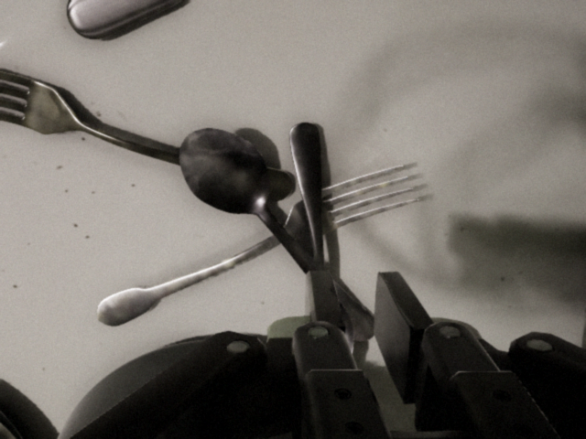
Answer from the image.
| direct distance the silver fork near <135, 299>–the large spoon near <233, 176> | 9 cm |
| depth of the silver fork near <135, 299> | 29 cm |
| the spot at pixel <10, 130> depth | 26 cm |
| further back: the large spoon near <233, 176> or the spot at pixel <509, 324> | The spot at pixel <509, 324> |
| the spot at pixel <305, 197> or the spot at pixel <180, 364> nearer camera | The spot at pixel <180, 364> |
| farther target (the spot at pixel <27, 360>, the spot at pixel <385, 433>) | The spot at pixel <27, 360> |
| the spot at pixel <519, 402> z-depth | 9 cm |
